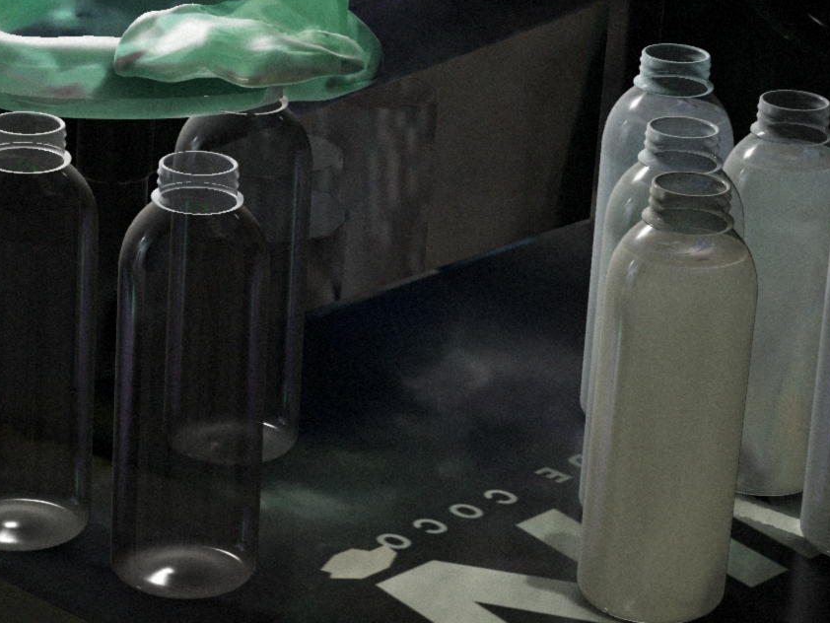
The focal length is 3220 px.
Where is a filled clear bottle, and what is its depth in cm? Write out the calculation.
Location: (635, 492)
Opposite edges: (594, 390), (745, 405)
Span in pixels = √((745 − 594)² + (405 − 390)²) = 152 px
Physical span ≈ 6.8 cm
Depth = focal length × physical span ÷ span in pixels = 3220 × 6.8 ÷ 152 = 144.1 cm
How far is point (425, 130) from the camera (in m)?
2.211
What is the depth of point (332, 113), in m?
2.197
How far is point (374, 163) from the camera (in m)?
2.199
